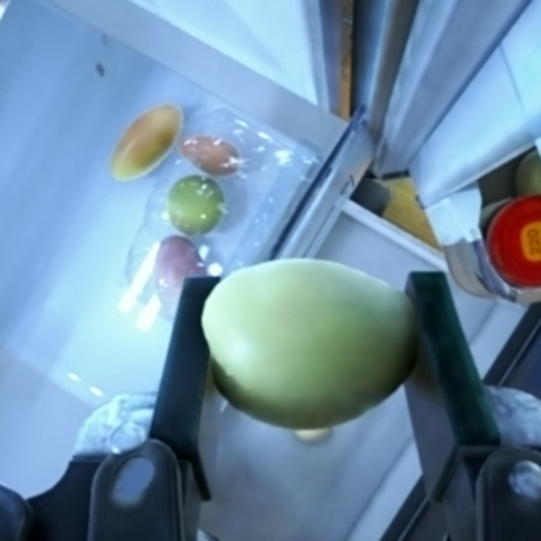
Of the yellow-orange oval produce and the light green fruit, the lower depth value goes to the light green fruit.
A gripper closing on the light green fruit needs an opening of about 3.7 centimetres.
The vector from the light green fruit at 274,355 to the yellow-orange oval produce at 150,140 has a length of 43.1 centimetres.
